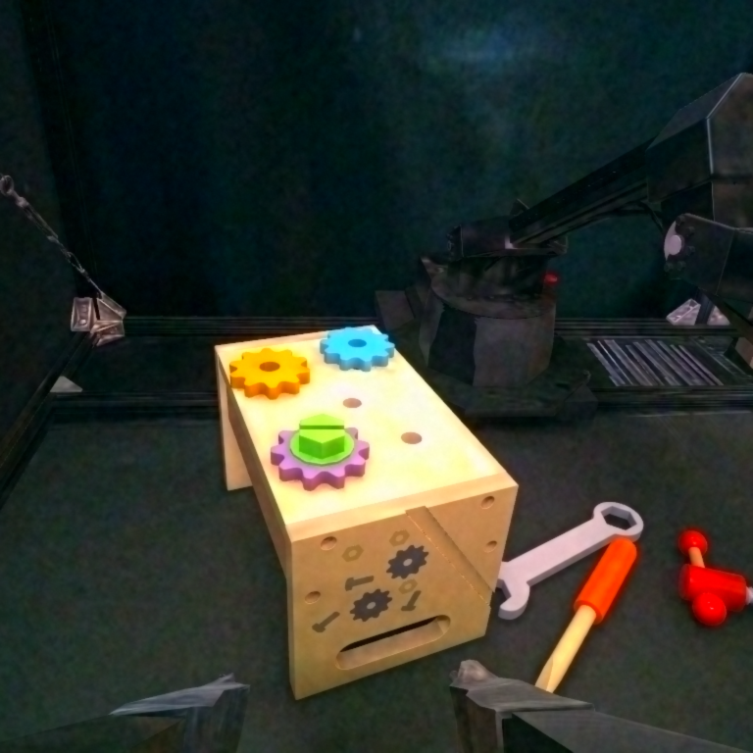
> Okay so which is closer to the fingers, the blue gear near <360, 344> or the green screw near <327, 447>?
1. the blue gear
2. the green screw
2
> fingertips to the gear near <255, 378> under 6 inches?
1. Yes
2. No
2
> Say whether the point at <741, 185> is less than 30 inches from the pincer tips.
1. No
2. Yes
2
> Is the orange screwdriver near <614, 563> left or right of the gripper, and by how much?
1. right by 6.7 inches
2. left by 6.7 inches
1
> my fingertips and the wooden toy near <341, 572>: how far apart?
1. 7.7 inches
2. 43.9 inches
3. 24.5 inches
4. 13.7 inches
1
> Which way, and how far, should the hand shift sideways to be centered on the purple gear near <310, 475>?
1. left by 1.1 inches
2. right by 1.1 inches
1
